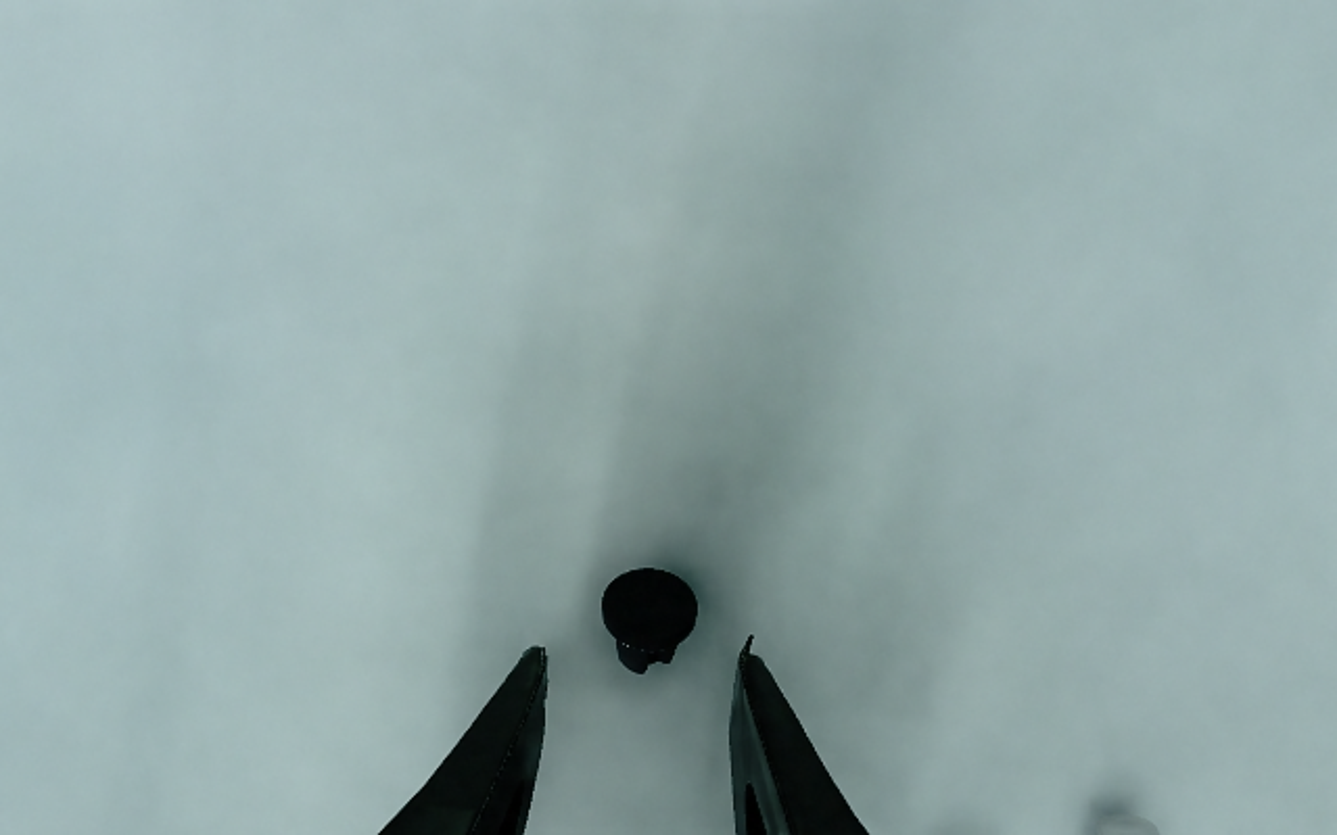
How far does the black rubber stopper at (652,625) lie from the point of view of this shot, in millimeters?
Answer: roughly 97 millimeters
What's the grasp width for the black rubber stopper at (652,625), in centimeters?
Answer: roughly 1.8 centimeters
